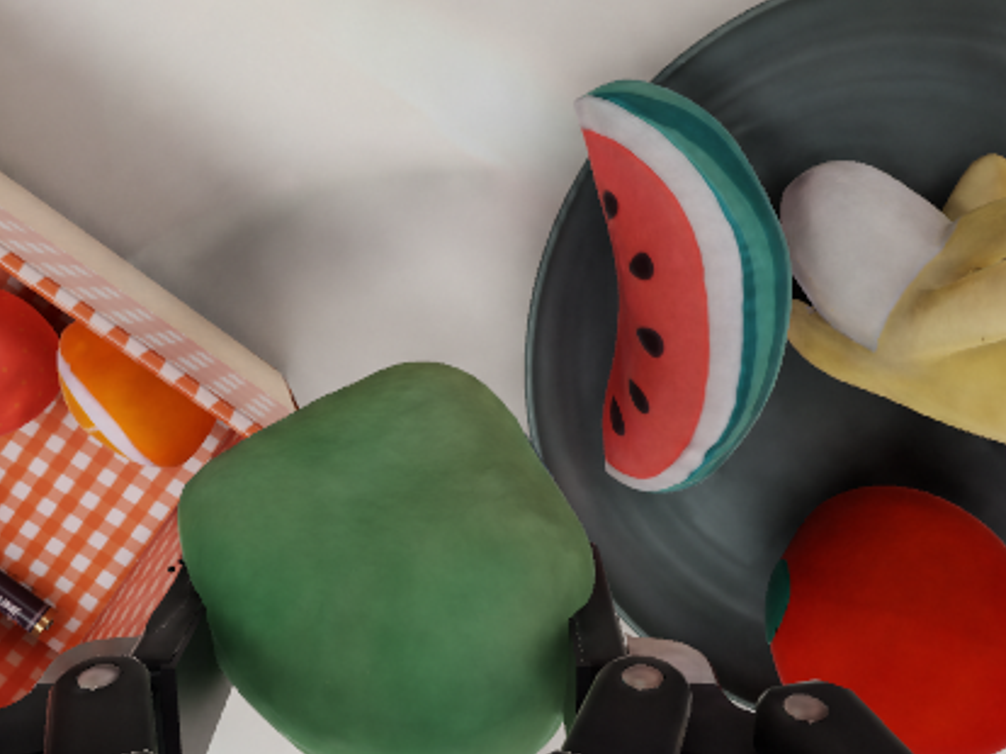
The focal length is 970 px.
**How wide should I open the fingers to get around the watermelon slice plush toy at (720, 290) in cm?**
5.1 cm

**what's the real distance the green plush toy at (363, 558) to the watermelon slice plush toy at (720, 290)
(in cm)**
15.8 cm

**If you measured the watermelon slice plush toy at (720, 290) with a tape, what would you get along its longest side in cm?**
11.8 cm

